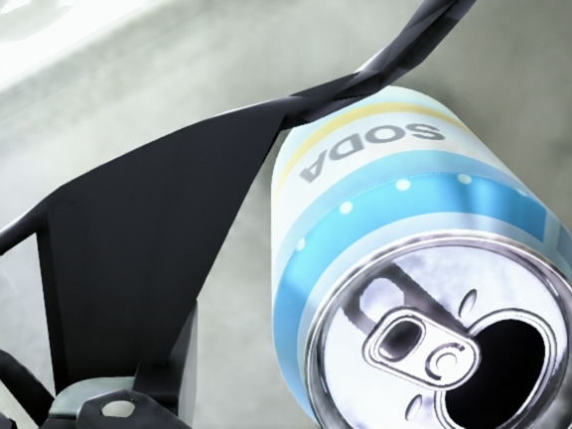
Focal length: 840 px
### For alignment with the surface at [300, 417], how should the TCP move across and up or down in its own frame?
left 15 mm and down 90 mm

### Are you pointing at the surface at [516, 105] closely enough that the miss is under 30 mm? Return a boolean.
false

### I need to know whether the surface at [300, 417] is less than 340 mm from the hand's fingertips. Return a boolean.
true

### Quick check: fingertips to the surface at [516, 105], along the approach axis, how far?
107 mm

